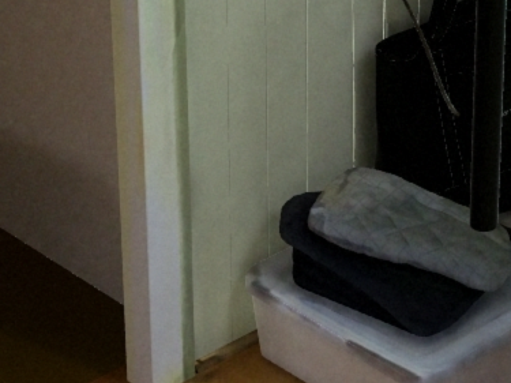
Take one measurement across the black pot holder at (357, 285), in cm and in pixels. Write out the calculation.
Physical size: about 32.2 cm
Edge pixels: (279, 220), (451, 325)
Size in the image = sqrt((451 - 279)^2 + (325 - 220)^2) = 202 px
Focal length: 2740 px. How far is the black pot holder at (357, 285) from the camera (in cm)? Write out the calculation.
Depth = focal length * physical size / size in the image = 2740 * 32.2 / 202 = 436.8 cm
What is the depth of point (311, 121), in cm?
434.9
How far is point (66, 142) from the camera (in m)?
4.474
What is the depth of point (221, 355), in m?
4.401
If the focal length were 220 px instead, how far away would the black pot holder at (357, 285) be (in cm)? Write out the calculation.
Depth = focal length * physical size / size in the image = 220 * 32.2 / 202 = 35.1 cm
